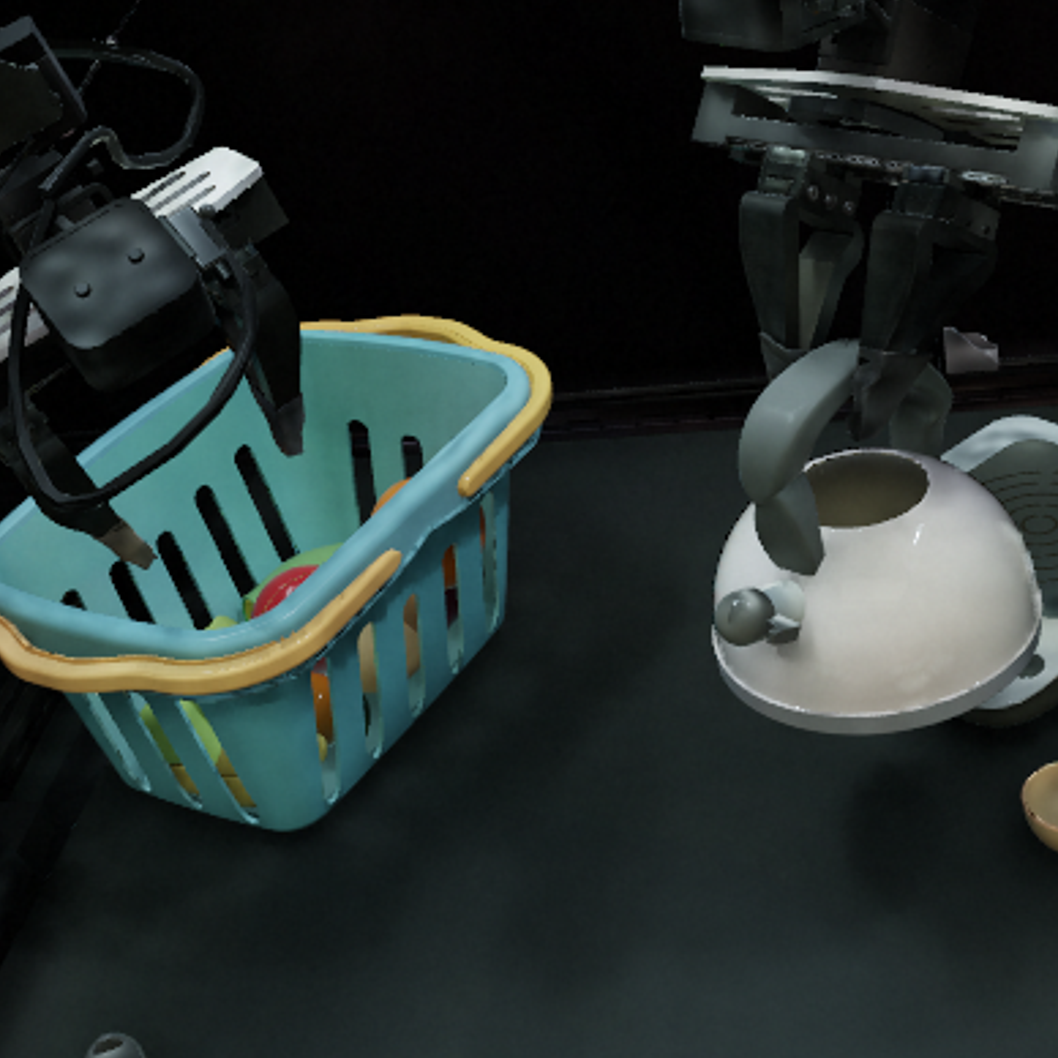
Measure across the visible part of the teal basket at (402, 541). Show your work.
Actual span ~ 26.0 cm
Edge pixels: (94, 738), (482, 332)
Span in pixels = sqrt((482 - 94)**2 + (738 - 332)**2) = 562 px
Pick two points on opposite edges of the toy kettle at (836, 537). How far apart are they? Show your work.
Actual span ~ 10.9 cm
Edge pixels: (726, 537), (1021, 537)
Span in pixels = 1021 - 726 = 295 px
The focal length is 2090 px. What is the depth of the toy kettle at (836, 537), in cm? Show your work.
Depth = focal length * actual span / span in pixels = 2090 * 10.9 / 295 = 77.2 cm
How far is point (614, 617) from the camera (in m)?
1.01
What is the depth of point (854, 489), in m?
0.84
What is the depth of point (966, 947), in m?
0.79
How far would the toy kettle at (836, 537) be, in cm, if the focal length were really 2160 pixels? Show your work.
Depth = focal length * actual span / span in pixels = 2160 * 10.9 / 295 = 79.8 cm
